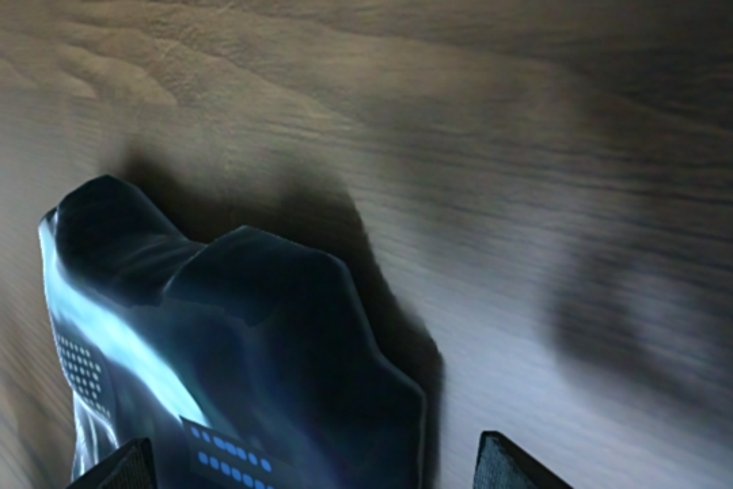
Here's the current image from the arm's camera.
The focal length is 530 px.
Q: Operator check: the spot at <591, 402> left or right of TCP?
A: right
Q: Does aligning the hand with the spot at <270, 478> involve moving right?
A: no
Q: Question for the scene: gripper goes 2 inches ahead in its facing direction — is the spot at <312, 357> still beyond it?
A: no
